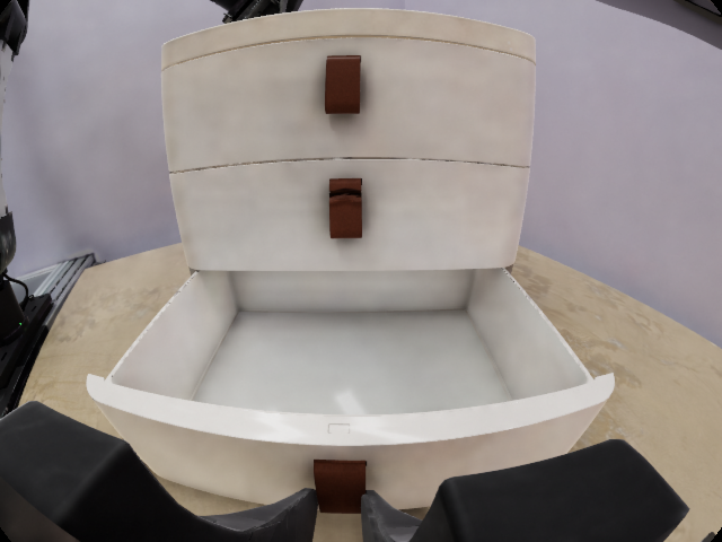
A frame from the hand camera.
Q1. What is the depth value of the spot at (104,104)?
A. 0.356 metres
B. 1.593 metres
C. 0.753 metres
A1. A

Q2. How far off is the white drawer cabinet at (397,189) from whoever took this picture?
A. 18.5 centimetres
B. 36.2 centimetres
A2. A

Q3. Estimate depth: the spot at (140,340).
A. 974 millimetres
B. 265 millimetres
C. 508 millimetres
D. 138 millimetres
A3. D

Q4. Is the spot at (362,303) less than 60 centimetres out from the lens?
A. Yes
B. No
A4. A

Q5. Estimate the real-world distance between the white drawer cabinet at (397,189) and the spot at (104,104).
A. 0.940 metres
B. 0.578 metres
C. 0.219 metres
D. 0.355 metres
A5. B

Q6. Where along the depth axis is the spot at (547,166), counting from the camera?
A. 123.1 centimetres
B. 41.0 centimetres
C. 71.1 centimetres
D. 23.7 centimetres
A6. B

